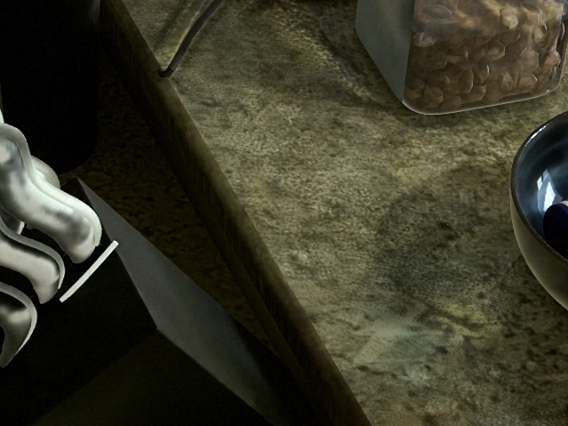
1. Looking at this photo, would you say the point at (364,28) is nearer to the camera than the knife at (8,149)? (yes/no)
no
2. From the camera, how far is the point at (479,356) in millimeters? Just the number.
1177
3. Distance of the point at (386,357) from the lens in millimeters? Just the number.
1172
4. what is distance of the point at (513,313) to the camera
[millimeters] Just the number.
1206
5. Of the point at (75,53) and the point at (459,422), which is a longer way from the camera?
point at (75,53)
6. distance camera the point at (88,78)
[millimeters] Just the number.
1413
